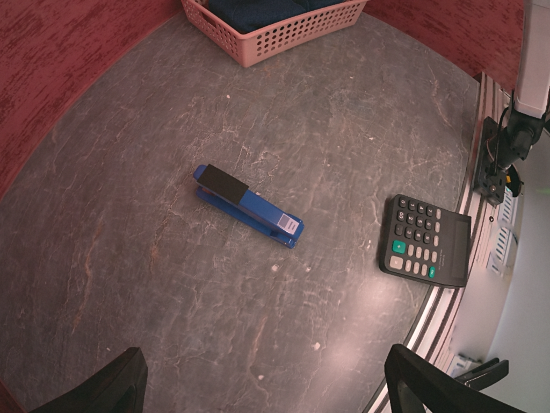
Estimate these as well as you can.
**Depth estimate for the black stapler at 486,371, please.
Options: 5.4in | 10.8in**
10.8in

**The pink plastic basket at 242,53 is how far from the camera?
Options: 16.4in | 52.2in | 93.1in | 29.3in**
16.4in

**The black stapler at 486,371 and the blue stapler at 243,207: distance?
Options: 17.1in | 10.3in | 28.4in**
17.1in

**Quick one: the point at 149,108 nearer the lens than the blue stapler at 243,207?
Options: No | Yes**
No

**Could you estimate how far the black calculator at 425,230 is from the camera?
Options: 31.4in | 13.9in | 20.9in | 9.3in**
13.9in

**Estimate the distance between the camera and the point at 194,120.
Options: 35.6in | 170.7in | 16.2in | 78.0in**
16.2in

